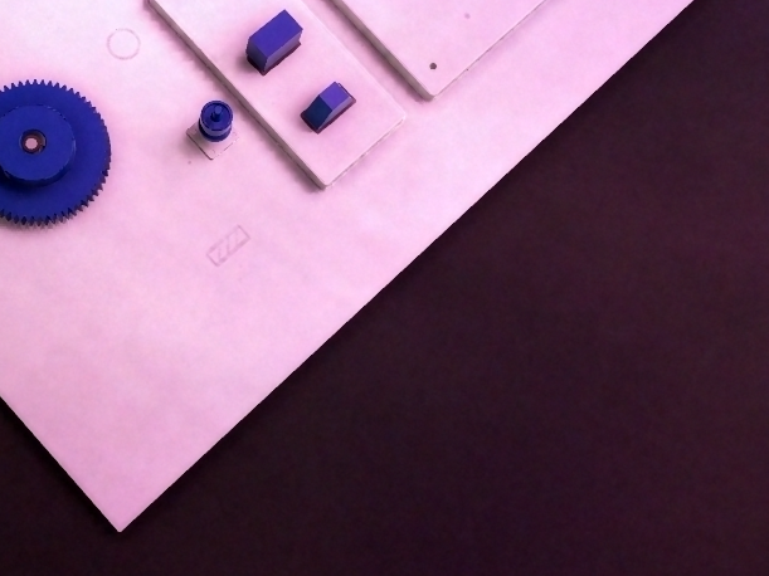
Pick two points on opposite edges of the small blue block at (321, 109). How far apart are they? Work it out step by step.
Actual size ≈ 2.2 cm
Edge pixels: (308, 121), (344, 90)
Size in the image = √((344 - 308)² + (121 - 90)²) = 48 px
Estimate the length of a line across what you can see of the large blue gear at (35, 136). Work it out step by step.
Actual size ≈ 6.2 cm
Edge pixels: (35, 79), (35, 222)
Size in the image = 222 - 79 = 143 px
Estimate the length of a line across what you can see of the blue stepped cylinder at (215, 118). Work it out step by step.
Actual size ≈ 1.8 cm
Edge pixels: (215, 100), (215, 141)
Size in the image = 141 - 100 = 41 px
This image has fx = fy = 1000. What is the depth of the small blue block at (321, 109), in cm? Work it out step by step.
Distance from the camera = focal length × actual size / size in the image = 1000 × 2.2 / 48 = 45.8 cm
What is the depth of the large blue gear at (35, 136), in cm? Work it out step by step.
Distance from the camera = focal length × actual size / size in the image = 1000 × 6.2 / 143 = 43.4 cm
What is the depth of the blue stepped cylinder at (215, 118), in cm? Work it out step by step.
Distance from the camera = focal length × actual size / size in the image = 1000 × 1.8 / 41 = 43.9 cm
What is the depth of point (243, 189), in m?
0.44
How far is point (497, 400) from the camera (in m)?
0.44
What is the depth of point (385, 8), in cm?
45.8
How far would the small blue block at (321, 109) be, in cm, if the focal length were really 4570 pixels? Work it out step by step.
Distance from the camera = focal length × actual size / size in the image = 4570 × 2.2 / 48 = 209.5 cm
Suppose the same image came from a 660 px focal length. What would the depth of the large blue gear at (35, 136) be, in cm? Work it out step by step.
Distance from the camera = focal length × actual size / size in the image = 660 × 6.2 / 143 = 28.6 cm
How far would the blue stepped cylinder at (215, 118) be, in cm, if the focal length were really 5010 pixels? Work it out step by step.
Distance from the camera = focal length × actual size / size in the image = 5010 × 1.8 / 41 = 220.0 cm
